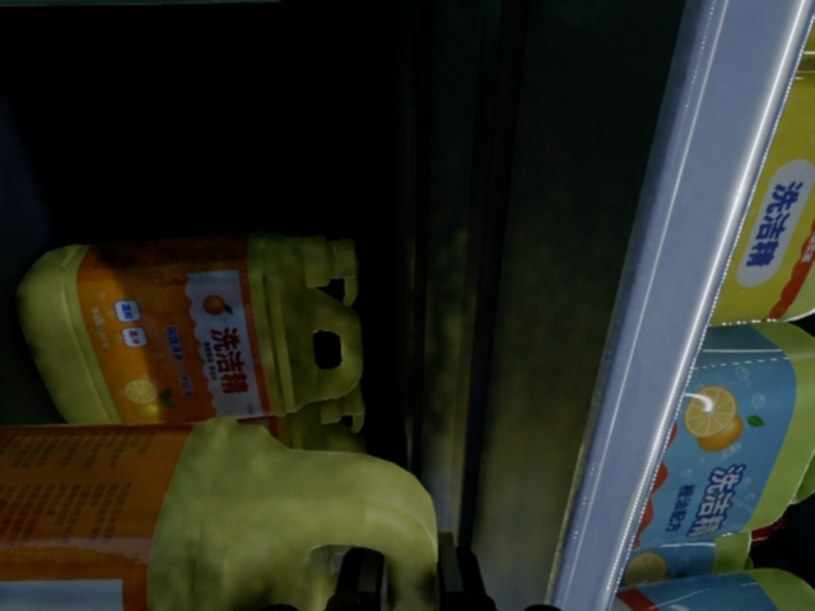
The gripper tips — how far from the yellow jug at (148, 349), in millimeters? 275
